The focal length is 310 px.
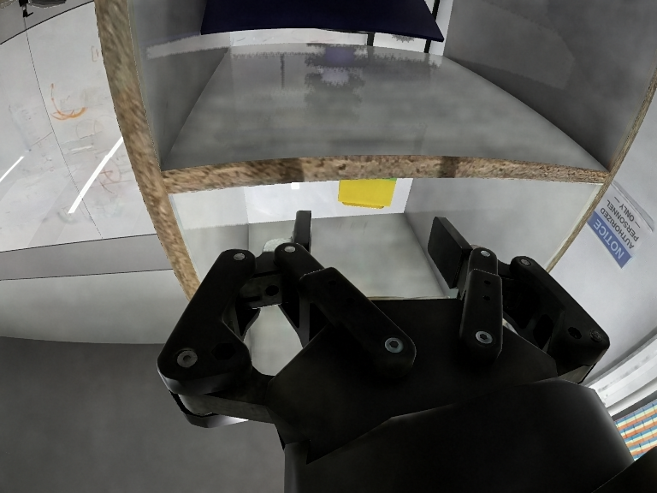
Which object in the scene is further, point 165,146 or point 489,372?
point 165,146

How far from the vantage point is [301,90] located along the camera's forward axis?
18.2 cm

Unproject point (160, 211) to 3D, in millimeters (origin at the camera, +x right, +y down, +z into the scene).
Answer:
(-76, -16, 125)

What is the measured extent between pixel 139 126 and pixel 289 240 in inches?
3.06

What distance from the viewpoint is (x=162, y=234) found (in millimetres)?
135

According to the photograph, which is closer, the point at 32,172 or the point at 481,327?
the point at 481,327

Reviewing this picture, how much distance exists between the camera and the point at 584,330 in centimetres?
7.5

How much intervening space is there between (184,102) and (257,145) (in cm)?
6.1

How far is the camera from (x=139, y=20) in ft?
0.239

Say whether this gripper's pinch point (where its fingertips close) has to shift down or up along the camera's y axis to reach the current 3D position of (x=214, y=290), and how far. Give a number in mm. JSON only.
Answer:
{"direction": "down", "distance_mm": 26}

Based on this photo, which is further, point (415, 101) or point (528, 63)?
point (528, 63)

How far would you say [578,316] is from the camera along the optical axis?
0.082 metres

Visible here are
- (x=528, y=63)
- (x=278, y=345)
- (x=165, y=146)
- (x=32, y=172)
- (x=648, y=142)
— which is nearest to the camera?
(x=165, y=146)

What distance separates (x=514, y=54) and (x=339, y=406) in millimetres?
339

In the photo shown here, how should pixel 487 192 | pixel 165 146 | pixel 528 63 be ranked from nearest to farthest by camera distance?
pixel 165 146 → pixel 528 63 → pixel 487 192

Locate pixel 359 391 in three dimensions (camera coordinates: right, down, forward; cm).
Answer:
(0.7, 3.3, 6.4)

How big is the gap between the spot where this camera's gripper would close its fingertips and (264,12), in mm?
164

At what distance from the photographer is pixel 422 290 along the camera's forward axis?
447mm

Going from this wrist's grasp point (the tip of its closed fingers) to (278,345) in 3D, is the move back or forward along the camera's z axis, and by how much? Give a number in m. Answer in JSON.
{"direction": "forward", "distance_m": 0.208}

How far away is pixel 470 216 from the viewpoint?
0.359 m

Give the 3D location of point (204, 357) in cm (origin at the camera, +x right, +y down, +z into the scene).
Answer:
(-3.0, 2.6, 6.6)

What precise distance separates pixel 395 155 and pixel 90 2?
1347 mm

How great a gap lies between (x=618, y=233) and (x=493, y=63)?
3.689ft

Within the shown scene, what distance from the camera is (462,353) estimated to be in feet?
0.233

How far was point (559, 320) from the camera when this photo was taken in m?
0.083

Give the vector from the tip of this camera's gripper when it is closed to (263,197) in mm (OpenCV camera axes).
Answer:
(-343, -228, 1302)

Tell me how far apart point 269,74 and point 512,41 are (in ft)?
0.807
